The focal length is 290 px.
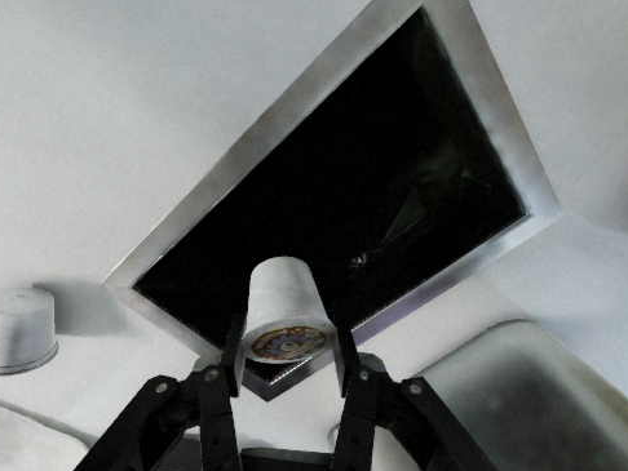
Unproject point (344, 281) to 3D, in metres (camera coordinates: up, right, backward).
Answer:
(-0.059, 0.035, -0.350)

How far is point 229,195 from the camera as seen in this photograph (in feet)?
1.605

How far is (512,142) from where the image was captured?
193 millimetres

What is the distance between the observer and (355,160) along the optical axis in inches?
19.28

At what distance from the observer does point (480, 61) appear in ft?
0.571

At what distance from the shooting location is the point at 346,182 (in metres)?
0.502

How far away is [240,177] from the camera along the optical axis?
18.4cm

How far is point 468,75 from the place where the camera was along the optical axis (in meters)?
0.176

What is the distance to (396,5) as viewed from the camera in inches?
6.29

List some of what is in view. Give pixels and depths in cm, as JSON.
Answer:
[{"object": "white coffee pod", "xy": [282, 283], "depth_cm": 14.5}]

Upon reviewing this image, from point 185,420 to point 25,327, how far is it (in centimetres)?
15.9

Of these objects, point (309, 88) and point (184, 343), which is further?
point (184, 343)

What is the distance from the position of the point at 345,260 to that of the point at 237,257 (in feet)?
0.804

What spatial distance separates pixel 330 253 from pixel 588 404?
0.938 feet

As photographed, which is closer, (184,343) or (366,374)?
(366,374)

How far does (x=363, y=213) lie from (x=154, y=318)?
302 millimetres

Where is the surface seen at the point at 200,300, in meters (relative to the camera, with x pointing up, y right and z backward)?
(-0.063, -0.108, -0.261)

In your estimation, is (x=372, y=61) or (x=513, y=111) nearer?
(x=513, y=111)
